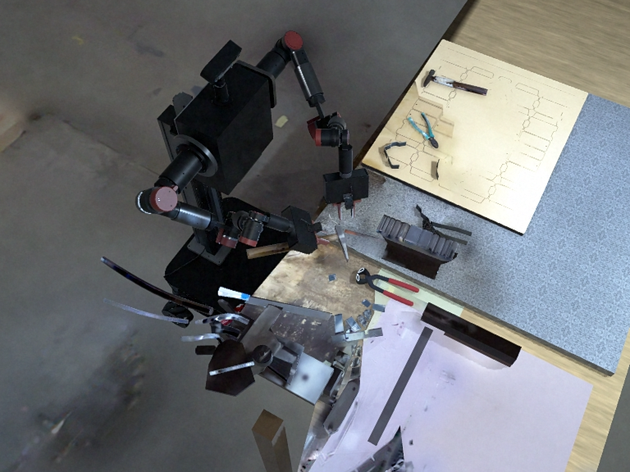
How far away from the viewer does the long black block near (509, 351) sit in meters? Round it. 1.9 m
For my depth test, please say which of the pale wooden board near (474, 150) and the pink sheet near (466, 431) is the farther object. the pale wooden board
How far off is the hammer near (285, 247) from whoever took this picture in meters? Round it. 2.0 m
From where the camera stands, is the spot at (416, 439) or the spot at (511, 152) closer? the spot at (416, 439)
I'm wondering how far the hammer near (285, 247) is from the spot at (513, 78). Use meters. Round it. 1.2 m
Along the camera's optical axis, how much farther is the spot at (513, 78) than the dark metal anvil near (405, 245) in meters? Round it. 0.5 m
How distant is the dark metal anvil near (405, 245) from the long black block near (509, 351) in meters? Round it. 0.5 m
